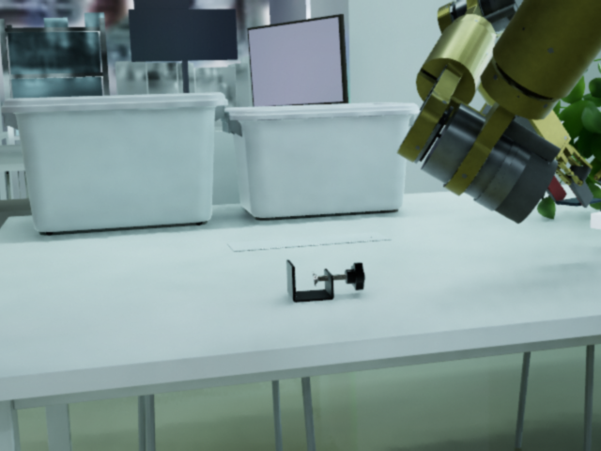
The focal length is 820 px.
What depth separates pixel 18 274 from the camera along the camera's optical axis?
50.82 inches

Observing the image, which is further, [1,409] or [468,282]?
[468,282]

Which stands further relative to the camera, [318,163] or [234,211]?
[234,211]

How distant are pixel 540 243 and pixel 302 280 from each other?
1.539 feet

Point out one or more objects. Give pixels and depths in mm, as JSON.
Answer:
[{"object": "white storage box", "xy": [300, 148], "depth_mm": 1731}, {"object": "black metal desk clamp", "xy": [358, 284], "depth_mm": 1090}]

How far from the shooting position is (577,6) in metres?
0.675

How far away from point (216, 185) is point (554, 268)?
3.804 feet

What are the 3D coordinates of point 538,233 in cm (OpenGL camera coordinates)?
(44.0, -1.5, -151.3)

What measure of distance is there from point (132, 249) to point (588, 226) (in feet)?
2.816

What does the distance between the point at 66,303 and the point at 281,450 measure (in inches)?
54.24

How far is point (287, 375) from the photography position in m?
1.000

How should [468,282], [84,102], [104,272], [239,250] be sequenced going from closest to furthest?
1. [468,282]
2. [104,272]
3. [239,250]
4. [84,102]

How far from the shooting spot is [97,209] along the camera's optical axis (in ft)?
5.431

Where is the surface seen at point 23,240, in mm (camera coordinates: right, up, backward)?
(-543, -29, -1609)

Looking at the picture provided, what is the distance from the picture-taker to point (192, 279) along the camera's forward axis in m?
1.221

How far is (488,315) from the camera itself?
3.227 feet

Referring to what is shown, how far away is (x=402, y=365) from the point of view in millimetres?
1034

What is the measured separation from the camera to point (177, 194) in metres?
1.688
